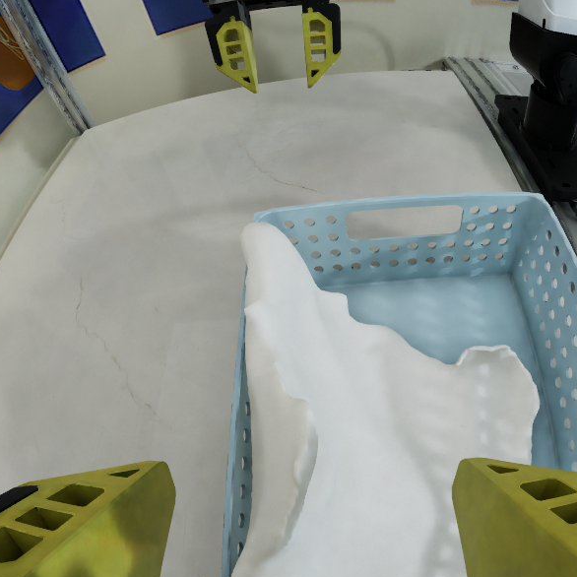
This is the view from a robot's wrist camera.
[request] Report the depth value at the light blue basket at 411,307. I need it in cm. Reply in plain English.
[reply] I'd say 29.1 centimetres.
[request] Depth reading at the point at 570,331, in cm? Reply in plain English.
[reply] About 19.7 centimetres from the camera.
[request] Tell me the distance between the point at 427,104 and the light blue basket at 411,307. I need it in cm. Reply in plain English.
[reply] They're about 34.3 centimetres apart.
